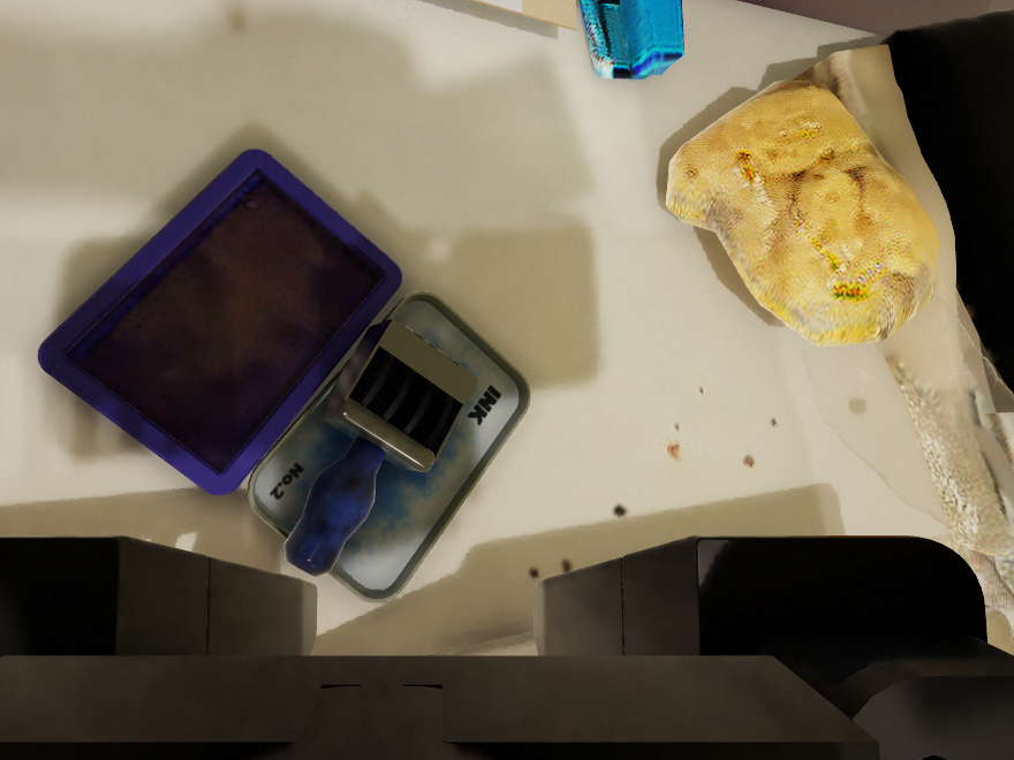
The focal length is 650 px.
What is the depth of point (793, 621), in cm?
6.6
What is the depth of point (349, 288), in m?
0.251
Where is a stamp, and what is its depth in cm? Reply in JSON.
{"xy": [422, 393], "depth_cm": 23.0}
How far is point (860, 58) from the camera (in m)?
0.319
